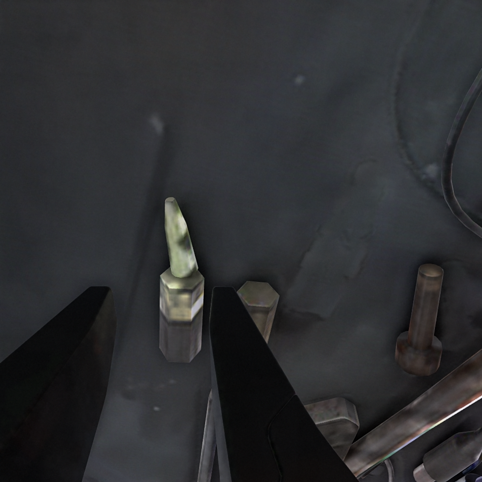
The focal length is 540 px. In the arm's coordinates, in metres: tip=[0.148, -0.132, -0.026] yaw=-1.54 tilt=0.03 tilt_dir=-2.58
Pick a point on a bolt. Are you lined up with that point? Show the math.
Bolt: pixel (420, 343)
Going straight down, the gripper lands at: (171, 259)
Error right in the picture: about 0.057 m
Error up in the picture: about -0.020 m
Picture right, in the arm's axes = (cos(yaw), sin(yaw)) = (cos(-1.54), sin(-1.54)) = (0.031, -1.000)
Picture up, in the arm's axes = (-sin(yaw), cos(yaw)) = (1.000, 0.031)
Move = error right * picture right + error up * picture up = 0.057 * (0.031, -1.000) + (-0.020) * (1.000, 0.031) = (-0.018, -0.058) m
Goal = tip + move = (0.148, -0.132) + (-0.018, -0.058) = (0.130, -0.190) m
Distance to move = sqrt((-0.018)^2 + (-0.058)^2) = 0.061 m
Lined up (within 0.02 m)? 0.061 >= 0.02, so no
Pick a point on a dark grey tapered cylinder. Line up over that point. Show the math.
Dark grey tapered cylinder: pixel (440, 458)
Going straight down, the gripper lands at: (171, 259)
Error right in the picture: about 0.073 m
Error up in the picture: about -0.067 m
Picture right, in the arm's axes = (cos(yaw), sin(yaw)) = (cos(-1.54), sin(-1.54)) = (0.031, -1.000)
Picture up, in the arm's axes = (-sin(yaw), cos(yaw)) = (1.000, 0.031)
Move = error right * picture right + error up * picture up = 0.073 * (0.031, -1.000) + (-0.067) * (1.000, 0.031) = (-0.065, -0.075) m
Goal = tip + move = (0.148, -0.132) + (-0.065, -0.075) = (0.083, -0.207) m
Distance to move = sqrt((-0.065)^2 + (-0.075)^2) = 0.099 m
Lined up before the move (within 0.02 m)? 0.099 >= 0.02, so no
